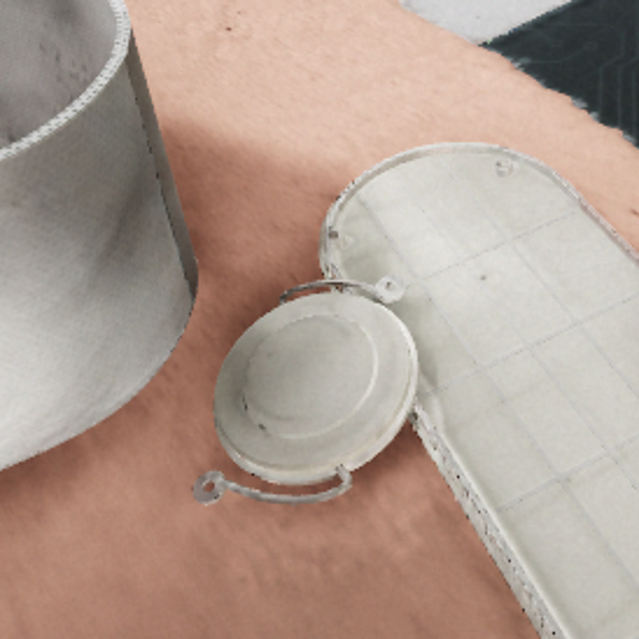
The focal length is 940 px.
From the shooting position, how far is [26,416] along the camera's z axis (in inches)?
6.43

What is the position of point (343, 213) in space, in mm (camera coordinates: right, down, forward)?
(5, -23, 199)

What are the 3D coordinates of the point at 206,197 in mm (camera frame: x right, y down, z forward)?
(-25, -28, 214)

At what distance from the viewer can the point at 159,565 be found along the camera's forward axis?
0.520 ft

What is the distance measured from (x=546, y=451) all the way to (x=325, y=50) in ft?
0.45

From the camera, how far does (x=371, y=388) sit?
0.16 m

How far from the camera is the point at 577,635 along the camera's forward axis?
0.14 meters

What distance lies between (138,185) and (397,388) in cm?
5.5

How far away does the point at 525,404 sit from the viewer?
161 mm

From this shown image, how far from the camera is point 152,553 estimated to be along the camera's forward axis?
0.16 meters

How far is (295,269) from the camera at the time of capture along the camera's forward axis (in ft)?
0.64

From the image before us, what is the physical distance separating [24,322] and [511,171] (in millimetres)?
103

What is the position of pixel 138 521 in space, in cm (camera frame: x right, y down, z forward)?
(-2.9, 3.2, 16.4)

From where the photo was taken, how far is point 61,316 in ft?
0.51

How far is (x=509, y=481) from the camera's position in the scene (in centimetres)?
15.2
